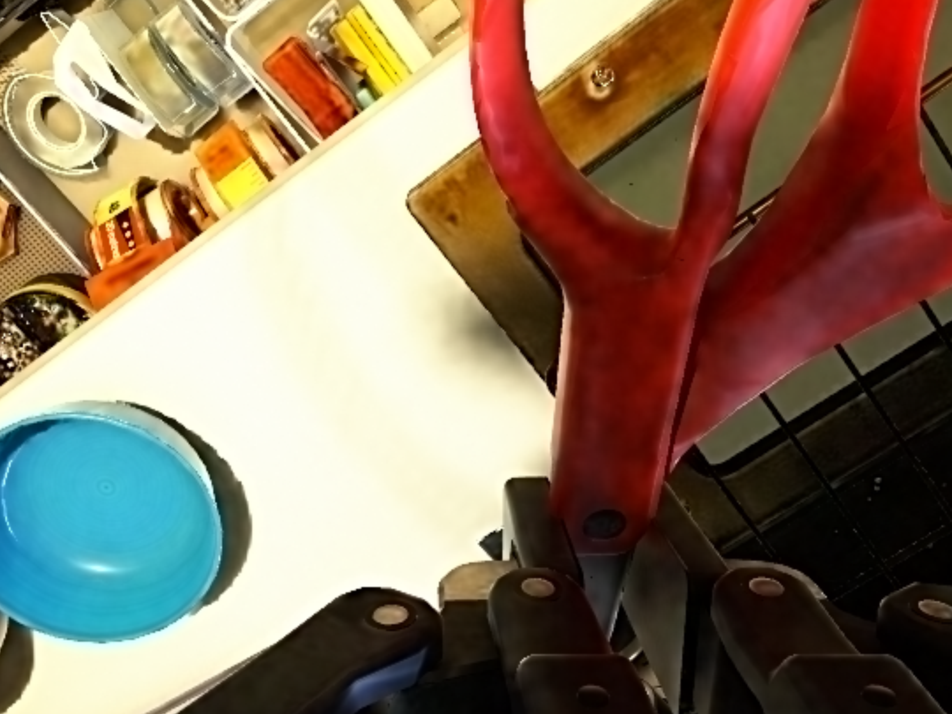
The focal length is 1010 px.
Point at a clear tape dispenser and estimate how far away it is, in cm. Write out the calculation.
Pixel: (152, 80)
Edge pixels: (80, 17), (190, 137)
Size in the image = sqrt((190 - 80)^2 + (137 - 17)^2) = 163 px
Real size: about 8.2 cm
Distance from the camera = focal length * real size / size in the image = 1010 * 8.2 / 163 = 50.8 cm
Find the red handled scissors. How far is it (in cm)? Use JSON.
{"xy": [840, 267], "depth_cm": 11.9}
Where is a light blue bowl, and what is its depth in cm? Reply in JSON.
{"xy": [71, 549], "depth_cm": 48.5}
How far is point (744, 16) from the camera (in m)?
0.104
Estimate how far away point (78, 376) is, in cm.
45.7
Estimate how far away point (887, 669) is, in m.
0.098
